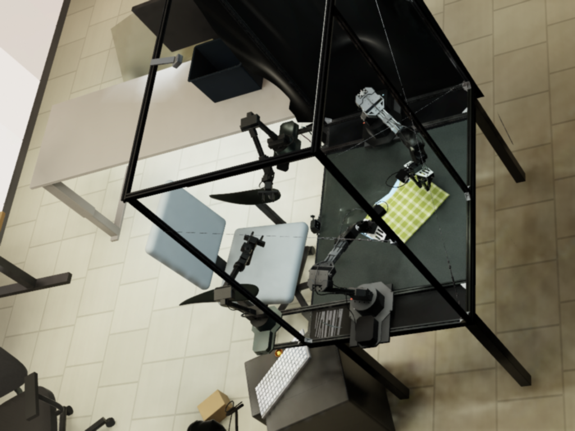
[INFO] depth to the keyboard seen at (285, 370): 459 cm
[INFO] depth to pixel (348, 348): 435 cm
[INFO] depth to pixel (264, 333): 440 cm
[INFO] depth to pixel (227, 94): 545 cm
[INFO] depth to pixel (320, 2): 423 cm
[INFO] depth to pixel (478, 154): 532 cm
